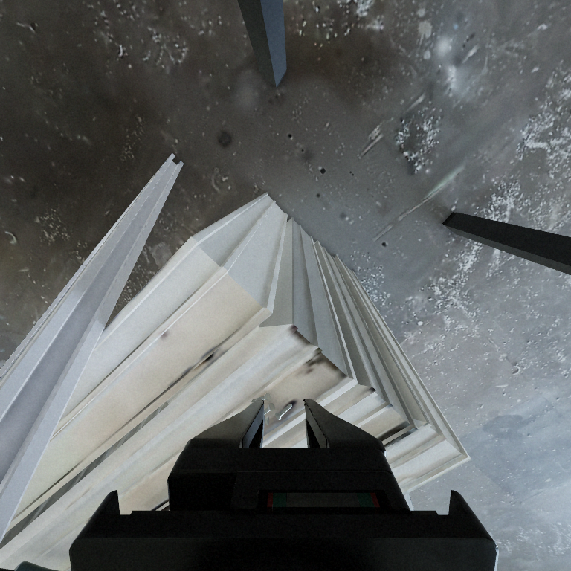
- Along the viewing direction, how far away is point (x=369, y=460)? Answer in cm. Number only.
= 8
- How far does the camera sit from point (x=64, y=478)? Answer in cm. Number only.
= 31
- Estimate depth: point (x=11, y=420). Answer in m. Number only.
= 0.16
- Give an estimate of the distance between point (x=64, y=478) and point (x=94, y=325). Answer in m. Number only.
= 0.23
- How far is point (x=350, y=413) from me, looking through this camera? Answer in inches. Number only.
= 10
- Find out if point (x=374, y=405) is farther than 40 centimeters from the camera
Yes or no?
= No
